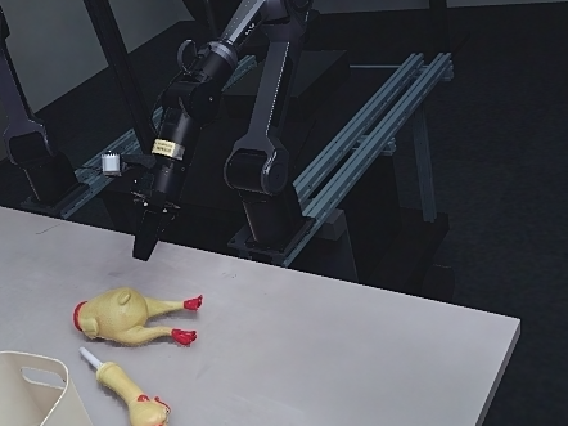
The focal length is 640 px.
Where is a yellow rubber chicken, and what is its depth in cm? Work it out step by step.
Position in the image: (121, 309)
Endpoints: (134, 344), (139, 292)
Size in the image = sqrt((139 - 134)^2 + (344 - 292)^2) = 52 px
Actual size: about 8.4 cm
Distance from the camera = focal length * actual size / size in the image = 640 * 8.4 / 52 = 103.4 cm
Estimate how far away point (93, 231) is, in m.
1.349
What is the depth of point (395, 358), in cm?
86.4
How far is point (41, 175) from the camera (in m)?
1.407
